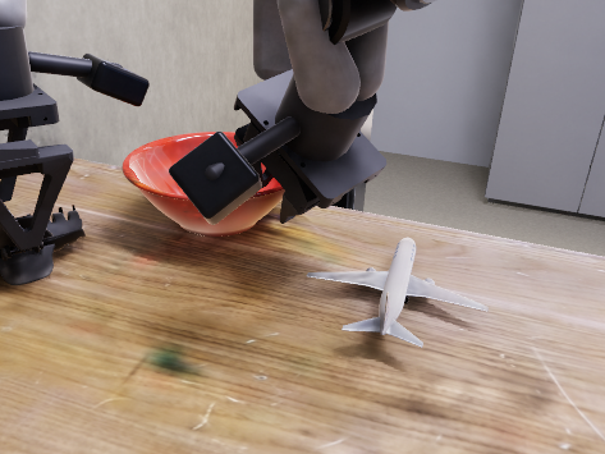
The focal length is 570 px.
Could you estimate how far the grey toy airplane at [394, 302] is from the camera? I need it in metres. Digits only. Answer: 0.39
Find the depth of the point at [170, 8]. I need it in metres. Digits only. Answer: 1.67
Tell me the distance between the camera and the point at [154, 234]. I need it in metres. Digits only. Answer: 0.51
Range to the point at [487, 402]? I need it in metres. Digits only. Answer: 0.34
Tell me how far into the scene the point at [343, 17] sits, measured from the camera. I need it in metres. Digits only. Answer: 0.30
